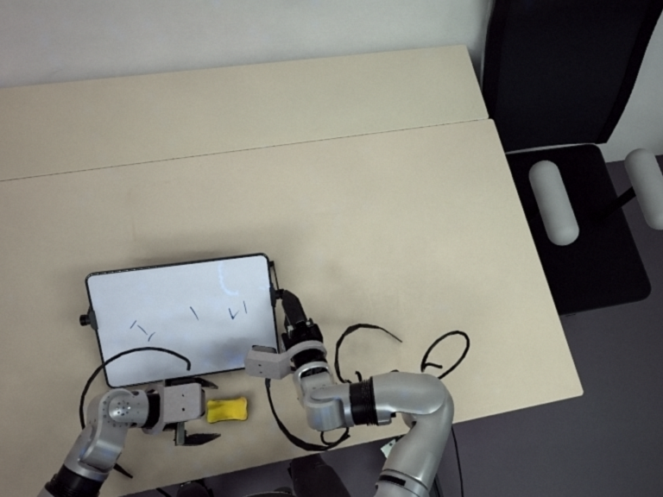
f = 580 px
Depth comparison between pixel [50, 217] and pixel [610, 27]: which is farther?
pixel [610, 27]
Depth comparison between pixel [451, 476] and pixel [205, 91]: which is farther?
pixel [451, 476]
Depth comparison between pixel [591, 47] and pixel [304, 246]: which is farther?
pixel [591, 47]
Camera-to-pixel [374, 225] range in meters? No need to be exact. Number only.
1.1
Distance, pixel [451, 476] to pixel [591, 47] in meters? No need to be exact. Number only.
1.2
